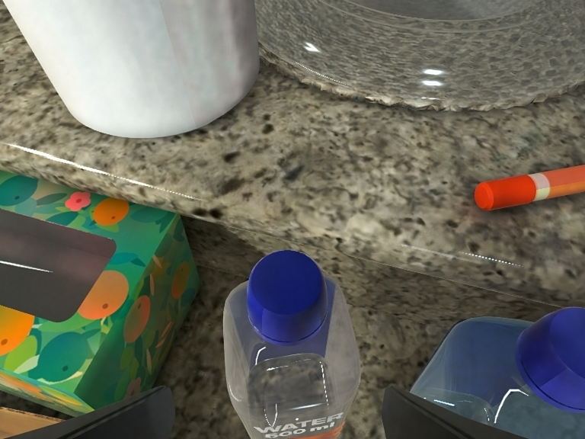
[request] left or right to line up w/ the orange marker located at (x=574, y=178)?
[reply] right
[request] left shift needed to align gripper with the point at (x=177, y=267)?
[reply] Yep
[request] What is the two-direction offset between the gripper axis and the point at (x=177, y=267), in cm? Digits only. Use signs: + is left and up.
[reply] (7.6, -7.2)
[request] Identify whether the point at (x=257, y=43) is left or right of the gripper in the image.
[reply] left
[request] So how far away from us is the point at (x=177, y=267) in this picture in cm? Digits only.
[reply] 28.9
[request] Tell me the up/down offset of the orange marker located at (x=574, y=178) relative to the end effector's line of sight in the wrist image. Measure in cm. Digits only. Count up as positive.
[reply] 0.4
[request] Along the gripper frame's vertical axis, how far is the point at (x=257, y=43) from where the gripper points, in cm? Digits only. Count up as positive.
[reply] 6.5
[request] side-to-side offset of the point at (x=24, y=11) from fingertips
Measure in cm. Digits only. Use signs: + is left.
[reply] 13.3
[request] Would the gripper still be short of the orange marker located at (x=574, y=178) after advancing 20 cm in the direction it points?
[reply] Nope
